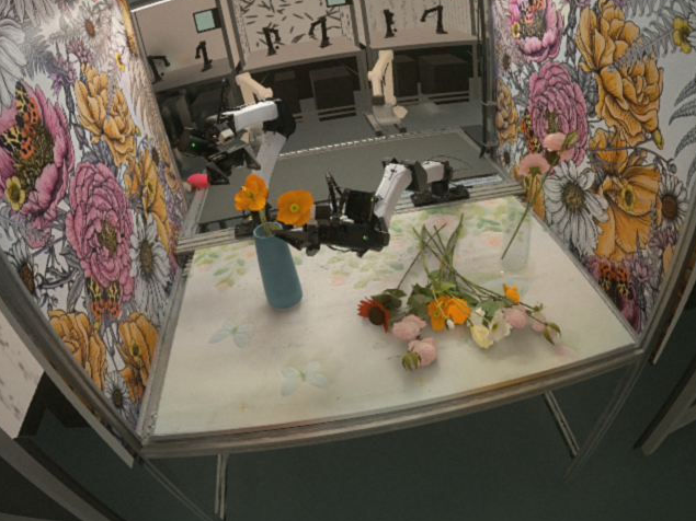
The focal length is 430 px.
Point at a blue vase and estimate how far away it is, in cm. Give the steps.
Location: (281, 263)
Edge pixels: (259, 270), (293, 261)
Span in the image = sqrt((293 - 259)^2 + (270 - 261)^2) = 35 px
Actual span ≈ 8.4 cm
Depth = focal length * actual span / span in the image = 430 * 8.4 / 35 = 103.2 cm
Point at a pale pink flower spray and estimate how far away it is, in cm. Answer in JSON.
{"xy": [419, 349], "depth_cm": 85.9}
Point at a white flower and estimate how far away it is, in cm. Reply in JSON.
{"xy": [494, 327], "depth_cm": 81.9}
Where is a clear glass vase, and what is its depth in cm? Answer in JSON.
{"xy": [513, 238], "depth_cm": 98.6}
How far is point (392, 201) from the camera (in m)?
1.024
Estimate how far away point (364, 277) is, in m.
1.150
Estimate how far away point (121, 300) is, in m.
0.977
